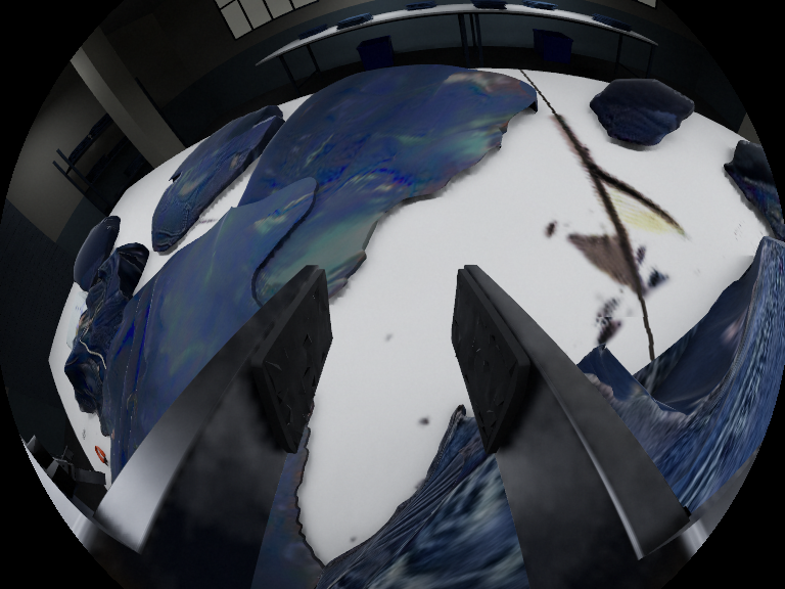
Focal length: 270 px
Lateral offset, tool tip to the spot at pixel (x=604, y=266)? Reply in plain English.
Answer:
Roughly 26.2 centimeters to the right for the spot at pixel (x=604, y=266).
How far is the spot at pixel (x=556, y=314) in front of your fingers, counting only the direction they point? Tell me briefly.
Answer:
I'd say 15.7 centimeters.
How far is it from the fingertips to the spot at pixel (x=413, y=407)? Tell me briefly.
Answer:
Something like 20.5 centimeters.
Should the hand be moved left or right to match up with the spot at pixel (x=556, y=314)? Tell me briefly.
Answer:
Looks like right.
I need the approach-axis distance from the fingertips to the spot at pixel (x=604, y=266). Tell me briefly.
Answer:
18.7 centimeters or so.
